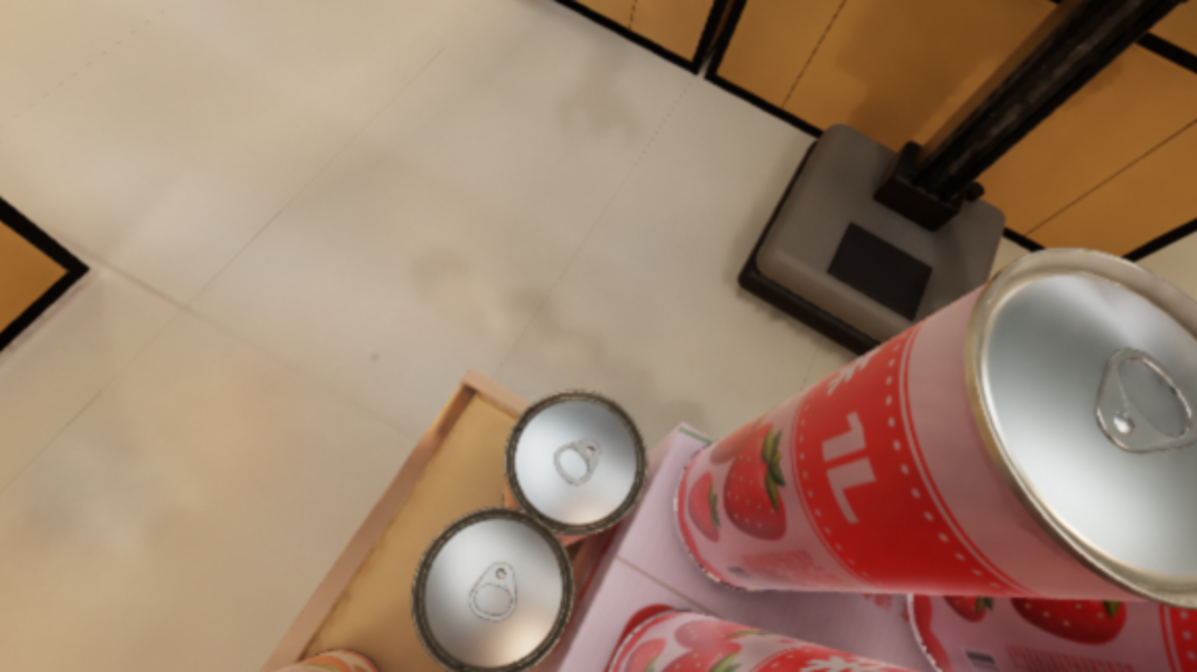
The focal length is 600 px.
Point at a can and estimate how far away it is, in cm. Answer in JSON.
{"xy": [474, 594], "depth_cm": 29.6}
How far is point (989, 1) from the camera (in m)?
1.21
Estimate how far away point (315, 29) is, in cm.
153.3
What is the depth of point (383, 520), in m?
0.49
